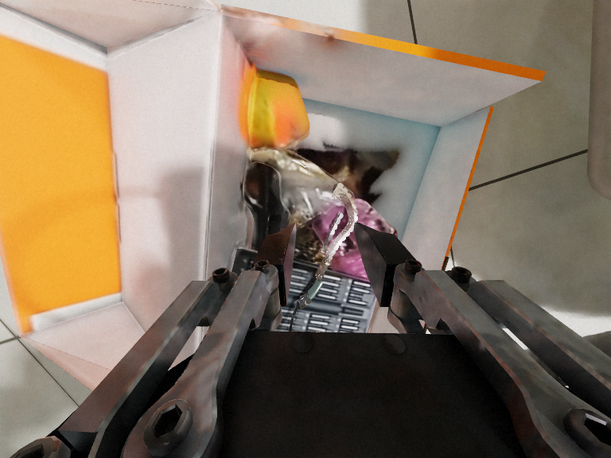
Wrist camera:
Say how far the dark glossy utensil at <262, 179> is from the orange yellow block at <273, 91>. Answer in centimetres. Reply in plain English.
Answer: Taking depth into account, the dark glossy utensil at <262, 179> and the orange yellow block at <273, 91> are 6.6 cm apart.
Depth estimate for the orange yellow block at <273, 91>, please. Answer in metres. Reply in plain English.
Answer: The orange yellow block at <273, 91> appears at a camera distance of 0.155 m.
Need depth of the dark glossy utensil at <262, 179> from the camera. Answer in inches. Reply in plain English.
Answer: The camera is separated from the dark glossy utensil at <262, 179> by 6.8 in.
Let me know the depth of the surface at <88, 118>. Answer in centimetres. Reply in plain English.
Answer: The surface at <88, 118> is at a depth of 19.3 cm.
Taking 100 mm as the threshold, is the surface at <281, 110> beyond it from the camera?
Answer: yes
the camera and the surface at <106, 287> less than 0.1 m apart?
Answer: no
